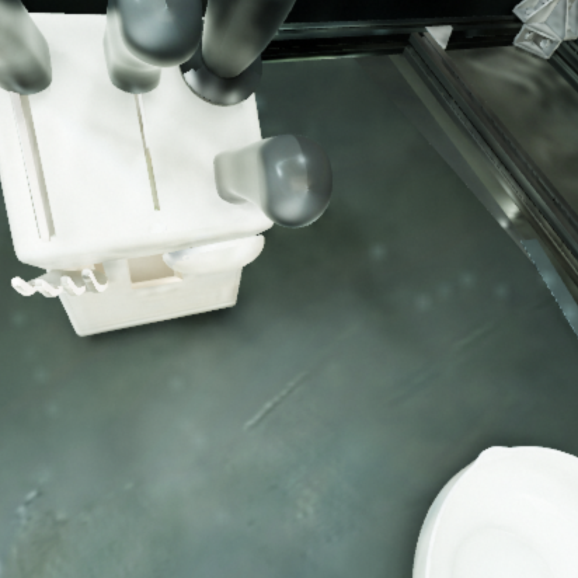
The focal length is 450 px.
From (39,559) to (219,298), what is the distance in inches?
4.72

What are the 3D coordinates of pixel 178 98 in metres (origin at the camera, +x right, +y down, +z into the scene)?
(-0.031, -0.054, 0.126)

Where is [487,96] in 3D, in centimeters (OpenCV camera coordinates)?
(17.4, -16.9, 38.0)

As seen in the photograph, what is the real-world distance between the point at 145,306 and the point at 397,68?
0.30 m

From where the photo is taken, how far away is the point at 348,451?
0.696 ft

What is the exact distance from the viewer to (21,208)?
4.56 inches

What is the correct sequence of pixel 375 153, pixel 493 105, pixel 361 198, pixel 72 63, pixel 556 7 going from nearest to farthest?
pixel 72 63
pixel 361 198
pixel 375 153
pixel 493 105
pixel 556 7

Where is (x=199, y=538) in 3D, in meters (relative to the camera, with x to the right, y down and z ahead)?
(-0.035, 0.099, 0.185)

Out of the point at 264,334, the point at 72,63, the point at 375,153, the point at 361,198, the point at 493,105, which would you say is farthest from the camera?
the point at 493,105

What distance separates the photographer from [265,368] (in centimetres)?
22.4

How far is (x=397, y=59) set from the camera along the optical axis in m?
0.38

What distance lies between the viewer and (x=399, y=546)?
0.647ft

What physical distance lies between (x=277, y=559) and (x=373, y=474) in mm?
55

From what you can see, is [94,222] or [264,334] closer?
[94,222]

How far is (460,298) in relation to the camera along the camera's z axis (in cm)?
26.7

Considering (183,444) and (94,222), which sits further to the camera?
(183,444)

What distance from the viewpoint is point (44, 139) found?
116 mm

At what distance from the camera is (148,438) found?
19.9 centimetres

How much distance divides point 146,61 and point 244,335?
164 mm

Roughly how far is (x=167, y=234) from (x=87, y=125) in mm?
35

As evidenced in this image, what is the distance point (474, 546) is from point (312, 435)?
81 millimetres

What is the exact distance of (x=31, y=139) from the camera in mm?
116

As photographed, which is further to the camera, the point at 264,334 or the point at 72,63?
the point at 264,334
